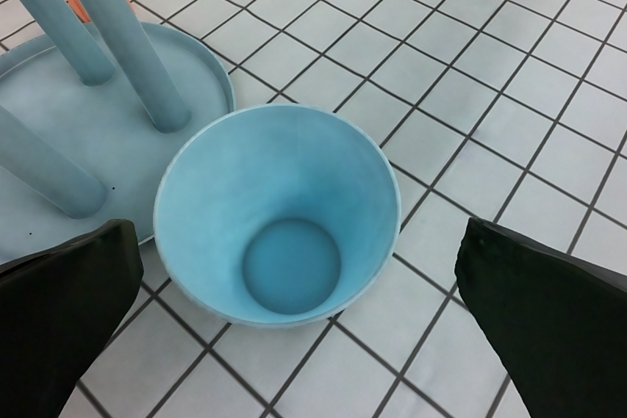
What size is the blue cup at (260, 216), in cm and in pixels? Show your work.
Actual size ≈ 7.6 cm
Endpoints: (153, 216), (401, 216)
Apparent size = 401 − 153 = 248 px
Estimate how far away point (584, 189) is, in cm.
19.6
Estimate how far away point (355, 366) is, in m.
0.156
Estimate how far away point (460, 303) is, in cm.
16.9
